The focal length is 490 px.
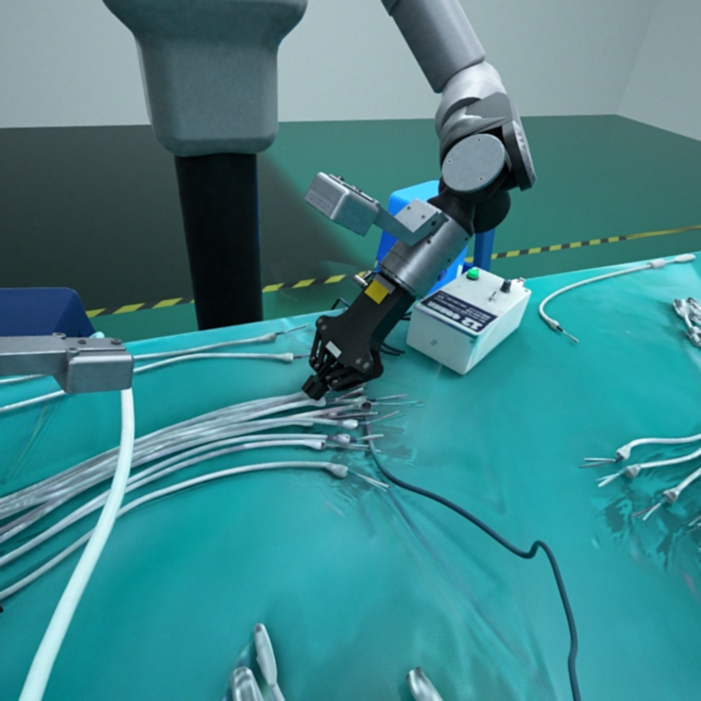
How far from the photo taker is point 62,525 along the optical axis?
1.303ft

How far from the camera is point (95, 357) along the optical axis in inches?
12.54

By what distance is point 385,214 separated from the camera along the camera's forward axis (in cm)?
39.6

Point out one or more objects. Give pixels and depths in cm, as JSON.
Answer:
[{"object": "white flexible cord", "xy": [121, 473], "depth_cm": 33.4}, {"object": "white control box", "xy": [472, 313], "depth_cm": 60.1}]

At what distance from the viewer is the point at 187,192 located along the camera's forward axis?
2.510 feet

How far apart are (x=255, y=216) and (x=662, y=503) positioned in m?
0.692

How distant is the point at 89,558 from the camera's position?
27.7cm

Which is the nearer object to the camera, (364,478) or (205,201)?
(364,478)

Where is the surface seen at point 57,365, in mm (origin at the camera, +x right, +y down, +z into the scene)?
(-185, 9, 308)

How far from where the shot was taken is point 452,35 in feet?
2.168

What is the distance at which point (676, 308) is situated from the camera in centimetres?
75.9

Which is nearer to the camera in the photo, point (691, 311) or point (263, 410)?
point (263, 410)

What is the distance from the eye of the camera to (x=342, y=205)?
35.5 centimetres

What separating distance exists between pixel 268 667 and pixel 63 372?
235mm

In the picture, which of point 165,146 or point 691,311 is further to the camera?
point 691,311

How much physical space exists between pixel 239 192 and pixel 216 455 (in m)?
0.462

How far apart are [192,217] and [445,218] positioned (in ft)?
1.609

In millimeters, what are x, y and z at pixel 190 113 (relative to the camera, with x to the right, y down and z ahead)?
(-217, -322, 662)
